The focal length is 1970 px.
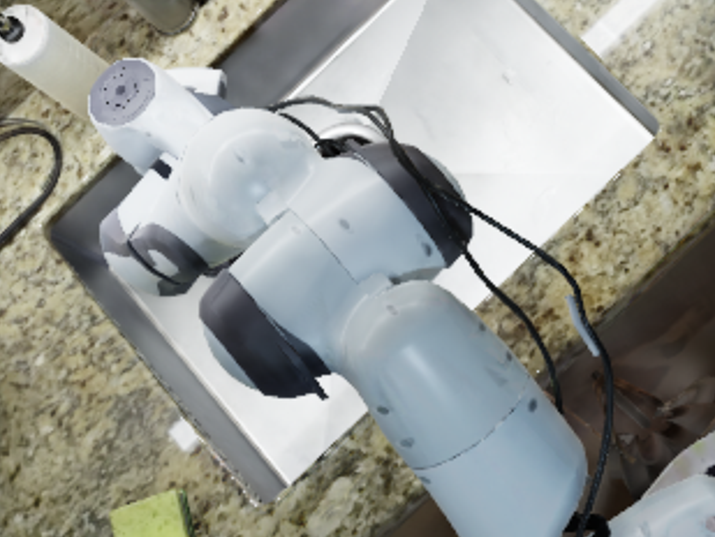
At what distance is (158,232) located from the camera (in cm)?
162.2

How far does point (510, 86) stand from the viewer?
6.753ft

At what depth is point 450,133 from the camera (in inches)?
81.56

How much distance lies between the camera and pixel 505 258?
201.0cm

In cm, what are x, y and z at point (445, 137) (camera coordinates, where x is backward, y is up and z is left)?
(-207.2, 13.8, -9.3)

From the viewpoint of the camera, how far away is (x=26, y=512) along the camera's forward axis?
1.95 meters

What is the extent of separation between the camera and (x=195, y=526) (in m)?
1.88

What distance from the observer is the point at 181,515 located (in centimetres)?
187.0

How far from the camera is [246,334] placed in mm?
1406

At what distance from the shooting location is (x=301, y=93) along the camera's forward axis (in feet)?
7.01
